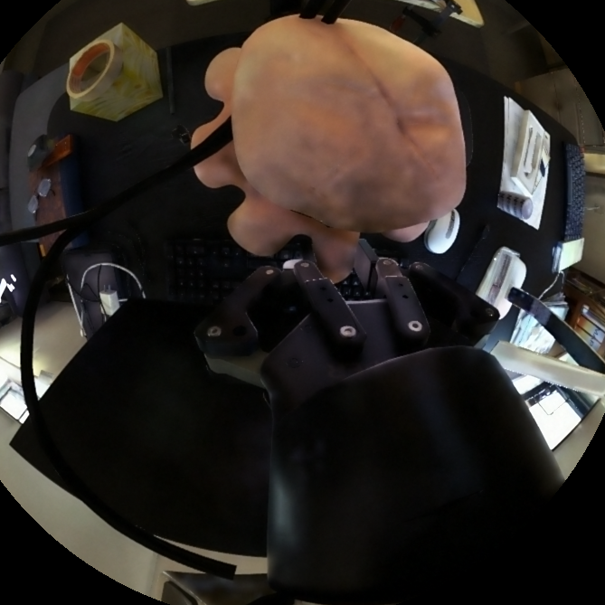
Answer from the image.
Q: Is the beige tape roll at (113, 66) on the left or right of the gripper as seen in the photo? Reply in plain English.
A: To grasp the beige tape roll at (113, 66), the jaws have to slide left.
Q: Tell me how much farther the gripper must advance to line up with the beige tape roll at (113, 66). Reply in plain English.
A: Along the gripper's pointing direction, the beige tape roll at (113, 66) lies ahead of the fingertips by 4.8 inches.
